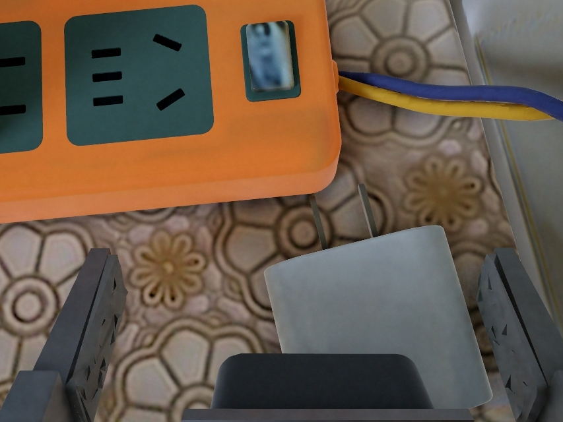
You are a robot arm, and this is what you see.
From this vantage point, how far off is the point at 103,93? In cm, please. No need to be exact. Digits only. 16
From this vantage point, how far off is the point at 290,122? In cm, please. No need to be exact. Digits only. 16
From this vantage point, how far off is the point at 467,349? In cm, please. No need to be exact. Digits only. 14
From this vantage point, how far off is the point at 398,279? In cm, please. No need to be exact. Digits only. 15
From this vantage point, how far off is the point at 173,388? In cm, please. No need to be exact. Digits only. 17
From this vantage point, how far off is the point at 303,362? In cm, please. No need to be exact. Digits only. 8
